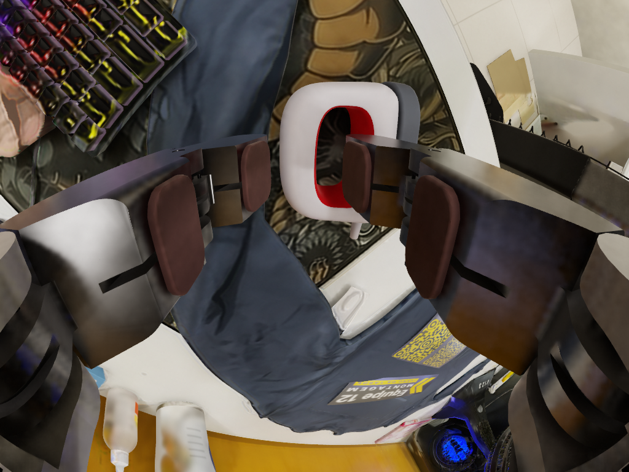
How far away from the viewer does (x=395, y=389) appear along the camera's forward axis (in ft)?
1.647

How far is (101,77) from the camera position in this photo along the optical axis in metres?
0.107

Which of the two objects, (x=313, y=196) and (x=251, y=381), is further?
(x=251, y=381)

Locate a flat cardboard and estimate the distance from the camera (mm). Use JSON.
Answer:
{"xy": [506, 81], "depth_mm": 1136}

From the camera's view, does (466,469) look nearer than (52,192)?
No

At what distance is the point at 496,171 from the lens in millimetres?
63

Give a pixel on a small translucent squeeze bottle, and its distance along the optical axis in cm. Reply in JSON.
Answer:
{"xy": [121, 399], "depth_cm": 26.6}

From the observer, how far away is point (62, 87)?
0.097m

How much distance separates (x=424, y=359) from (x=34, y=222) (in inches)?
22.12

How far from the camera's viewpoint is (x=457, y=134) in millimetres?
244

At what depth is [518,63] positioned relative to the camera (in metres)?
1.102

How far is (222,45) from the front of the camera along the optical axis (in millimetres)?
143

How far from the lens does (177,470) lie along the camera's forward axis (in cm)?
22.9

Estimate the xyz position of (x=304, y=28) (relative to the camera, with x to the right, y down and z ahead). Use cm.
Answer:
(-0.7, -14.7, 15.8)

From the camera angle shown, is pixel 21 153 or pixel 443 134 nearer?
pixel 21 153

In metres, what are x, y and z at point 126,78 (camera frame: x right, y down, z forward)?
(-0.108, -0.090, 0.115)

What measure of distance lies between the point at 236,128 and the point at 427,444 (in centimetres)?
129.5

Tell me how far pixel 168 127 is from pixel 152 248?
14.1 cm

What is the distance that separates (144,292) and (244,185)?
0.066 metres
